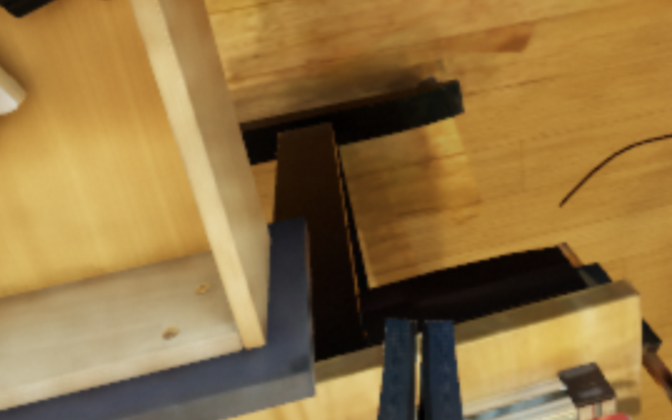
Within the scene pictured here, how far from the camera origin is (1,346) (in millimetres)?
395

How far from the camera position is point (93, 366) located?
361 mm

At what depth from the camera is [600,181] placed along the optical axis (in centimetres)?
134.1

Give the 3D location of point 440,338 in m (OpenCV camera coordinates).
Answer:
(0.023, 0.025, 0.125)

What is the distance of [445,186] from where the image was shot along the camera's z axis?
51.70 inches

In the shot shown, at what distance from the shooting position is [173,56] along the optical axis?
26.4 centimetres

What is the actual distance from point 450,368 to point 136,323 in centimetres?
30.1

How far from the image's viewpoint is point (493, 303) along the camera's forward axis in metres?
0.612

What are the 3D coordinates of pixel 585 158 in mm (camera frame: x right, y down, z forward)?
(603, -125, 1304)

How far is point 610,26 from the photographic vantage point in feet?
3.703

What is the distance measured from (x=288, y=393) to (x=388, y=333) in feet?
0.758

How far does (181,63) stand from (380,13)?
89.2cm

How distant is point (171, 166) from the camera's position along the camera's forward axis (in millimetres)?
395

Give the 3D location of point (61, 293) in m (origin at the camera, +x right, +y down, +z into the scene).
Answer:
(-0.177, 0.049, 0.428)

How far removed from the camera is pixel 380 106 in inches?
40.68
